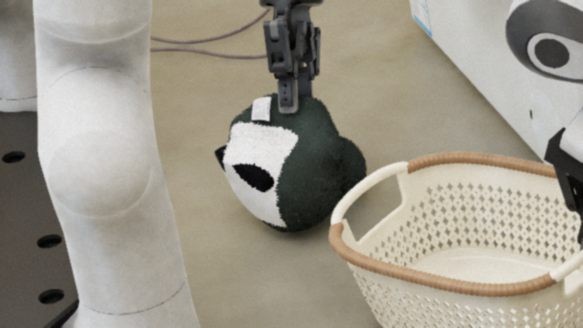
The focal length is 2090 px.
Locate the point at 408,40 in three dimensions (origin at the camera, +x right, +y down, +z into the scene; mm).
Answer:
(156, -164, 2781)

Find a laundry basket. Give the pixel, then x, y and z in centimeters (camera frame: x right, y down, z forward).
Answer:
(545,290), at (24.9, 12.4, 205.0)

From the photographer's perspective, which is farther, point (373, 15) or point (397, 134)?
point (373, 15)

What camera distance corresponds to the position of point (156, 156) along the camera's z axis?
195.9 centimetres

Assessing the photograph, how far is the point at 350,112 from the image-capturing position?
2.64m

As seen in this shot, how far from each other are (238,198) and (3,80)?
0.31m

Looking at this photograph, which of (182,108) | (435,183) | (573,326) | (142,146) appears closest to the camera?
(142,146)

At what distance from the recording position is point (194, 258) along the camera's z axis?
2.40m

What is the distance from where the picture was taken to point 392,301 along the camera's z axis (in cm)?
215.0

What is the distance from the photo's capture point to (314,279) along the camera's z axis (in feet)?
7.64

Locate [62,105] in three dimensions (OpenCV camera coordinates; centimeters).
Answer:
(-21.2, -5.4, 193.3)

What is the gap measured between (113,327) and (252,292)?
289 mm

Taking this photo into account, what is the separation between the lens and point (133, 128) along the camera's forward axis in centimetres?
191.4

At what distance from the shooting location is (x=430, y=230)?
2308 mm

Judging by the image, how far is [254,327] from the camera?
2.27 meters

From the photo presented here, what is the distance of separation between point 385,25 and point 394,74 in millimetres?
139

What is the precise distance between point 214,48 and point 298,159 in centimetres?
52.8

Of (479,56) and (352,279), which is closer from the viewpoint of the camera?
(352,279)
